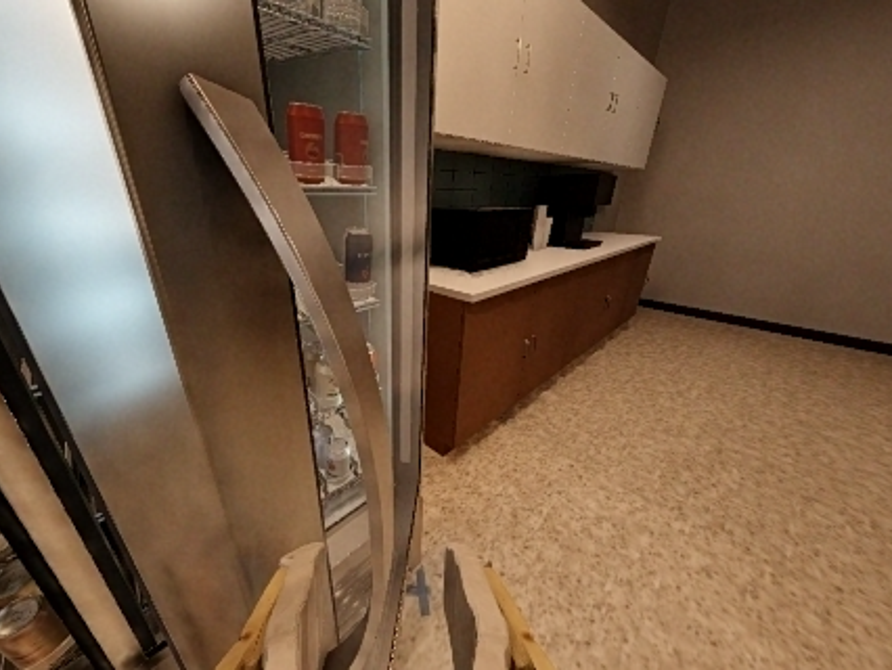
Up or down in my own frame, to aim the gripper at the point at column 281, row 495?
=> Up.
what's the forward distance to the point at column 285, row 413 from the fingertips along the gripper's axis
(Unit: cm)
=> 0.7 centimeters.
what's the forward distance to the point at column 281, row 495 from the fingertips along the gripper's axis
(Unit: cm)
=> 0.5 centimeters.
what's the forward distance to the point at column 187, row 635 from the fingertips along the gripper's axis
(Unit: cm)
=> 0.7 centimeters.
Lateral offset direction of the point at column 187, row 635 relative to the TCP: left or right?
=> Left.
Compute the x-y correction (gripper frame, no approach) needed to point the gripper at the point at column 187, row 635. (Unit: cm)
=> 8.9 centimeters to the left / 4.1 centimeters down.
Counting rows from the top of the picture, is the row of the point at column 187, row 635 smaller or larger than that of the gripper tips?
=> Larger.
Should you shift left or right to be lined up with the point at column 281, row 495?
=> Left.
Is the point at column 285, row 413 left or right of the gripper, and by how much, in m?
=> 0.042 meters to the left.
